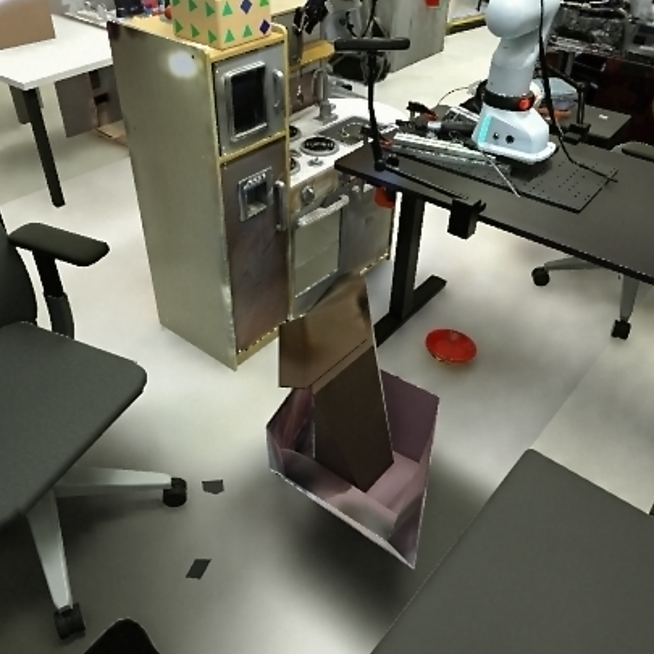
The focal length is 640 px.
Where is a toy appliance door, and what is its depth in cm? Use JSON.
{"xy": [264, 97], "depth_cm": 168.5}
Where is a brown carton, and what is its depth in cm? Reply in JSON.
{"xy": [336, 341], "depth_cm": 141.6}
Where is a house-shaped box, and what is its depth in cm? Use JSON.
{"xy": [228, 15], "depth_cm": 149.8}
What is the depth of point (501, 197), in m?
1.62
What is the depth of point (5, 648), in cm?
140.4
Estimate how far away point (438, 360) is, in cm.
217.7
